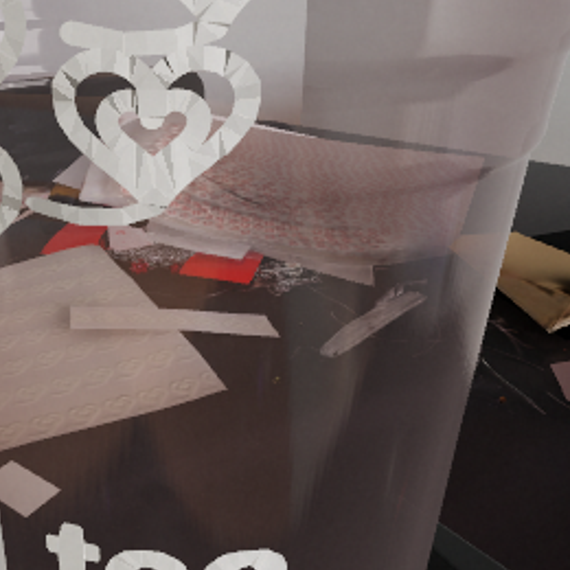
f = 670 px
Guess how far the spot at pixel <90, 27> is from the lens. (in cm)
3.5
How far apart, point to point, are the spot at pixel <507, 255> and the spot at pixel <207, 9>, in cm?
33.1
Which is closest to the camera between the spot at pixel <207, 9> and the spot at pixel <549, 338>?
spot at pixel <207, 9>
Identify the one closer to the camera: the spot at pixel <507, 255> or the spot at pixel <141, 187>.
spot at pixel <141, 187>
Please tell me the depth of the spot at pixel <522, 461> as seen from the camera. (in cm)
24.6
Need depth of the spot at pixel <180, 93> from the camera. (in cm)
3.8
